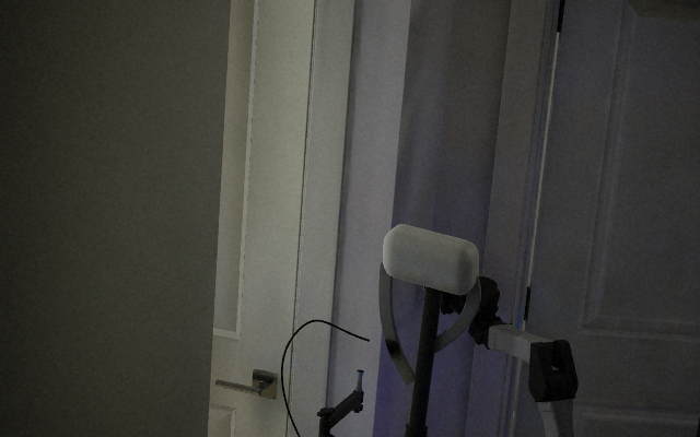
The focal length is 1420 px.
How far do you reckon the vr headset at (455, 256) is from the spot at (197, 11)? -> Around 79 cm, point to point.
Compared with the vr headset at (455, 256), is the spot at (676, 131) farther from the camera? -> yes
Who's closer to the camera, the spot at (506, 30) or the spot at (151, 310)? -> The spot at (151, 310) is in front.
depth check: the spot at (248, 120) vs the spot at (197, 11), which is farther -> The more distant is the spot at (248, 120).
I need to know which is nearer the camera, the spot at (55, 196) or the spot at (494, 16). -> The spot at (55, 196), it seems.
What's the distance between the spot at (151, 310) and the spot at (506, 30)? -> About 158 cm, straight-line.
How far is it from the spot at (676, 131) over to the spot at (248, 120)? -> Around 106 cm, point to point.
